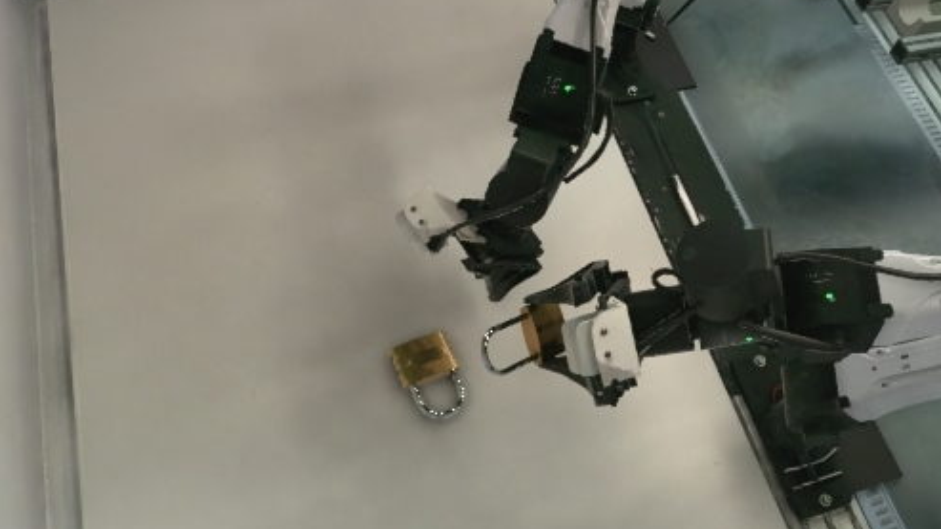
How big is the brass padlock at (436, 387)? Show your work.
Actual span ≈ 9.9 cm
Opposite edges: (415, 338), (448, 416)
Apparent span = √((448 − 415)² + (416 − 338)²) = 85 px
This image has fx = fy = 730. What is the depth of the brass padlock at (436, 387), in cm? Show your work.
Depth = focal length × actual span / apparent span = 730 × 9.9 / 85 = 85.0 cm
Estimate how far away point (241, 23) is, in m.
1.032
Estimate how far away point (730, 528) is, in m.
0.808
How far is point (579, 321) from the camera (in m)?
0.530
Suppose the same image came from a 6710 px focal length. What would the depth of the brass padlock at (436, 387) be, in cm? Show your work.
Depth = focal length × actual span / apparent span = 6710 × 9.9 / 85 = 781.5 cm
